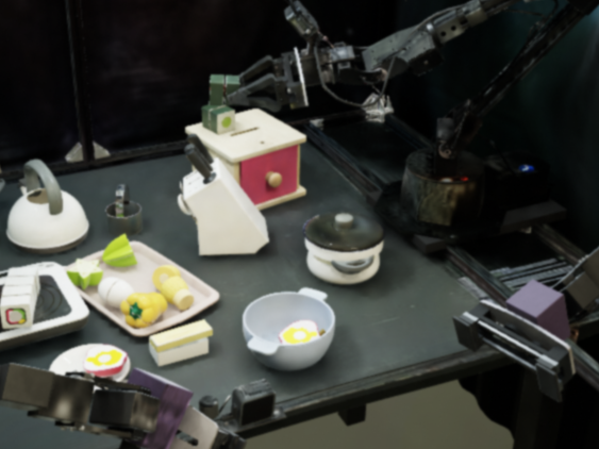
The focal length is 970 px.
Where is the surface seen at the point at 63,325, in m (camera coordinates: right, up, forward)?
(-0.310, -0.132, 1.277)

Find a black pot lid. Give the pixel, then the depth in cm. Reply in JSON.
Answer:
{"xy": [339, 228], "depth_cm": 142.3}

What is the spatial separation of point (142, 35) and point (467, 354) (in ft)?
2.674

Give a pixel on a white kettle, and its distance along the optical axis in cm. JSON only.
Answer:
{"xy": [53, 222], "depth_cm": 147.5}

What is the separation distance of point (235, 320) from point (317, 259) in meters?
0.161

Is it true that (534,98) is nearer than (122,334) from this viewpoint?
No

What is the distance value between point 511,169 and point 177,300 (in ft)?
1.912

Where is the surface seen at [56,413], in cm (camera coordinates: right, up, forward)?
(-18.8, -14.6, 75.2)

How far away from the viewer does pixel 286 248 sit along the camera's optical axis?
1.517 metres

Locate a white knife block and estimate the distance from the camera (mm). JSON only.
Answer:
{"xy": [223, 233], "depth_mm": 1469}

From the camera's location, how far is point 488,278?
4.680 ft

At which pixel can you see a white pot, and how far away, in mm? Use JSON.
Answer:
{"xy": [343, 271], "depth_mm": 1401}

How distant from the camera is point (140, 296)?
51.17 inches

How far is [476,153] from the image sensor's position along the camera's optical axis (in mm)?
1792

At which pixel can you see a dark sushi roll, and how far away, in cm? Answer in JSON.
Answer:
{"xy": [217, 95], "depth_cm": 145.6}

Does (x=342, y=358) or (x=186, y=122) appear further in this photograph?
(x=186, y=122)

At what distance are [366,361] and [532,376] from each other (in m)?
0.413

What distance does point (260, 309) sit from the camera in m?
1.301

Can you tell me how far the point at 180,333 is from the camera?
4.140 ft

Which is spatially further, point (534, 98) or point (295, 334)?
point (534, 98)

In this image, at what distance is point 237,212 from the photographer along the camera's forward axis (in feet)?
4.770

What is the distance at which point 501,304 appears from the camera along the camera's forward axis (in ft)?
4.547
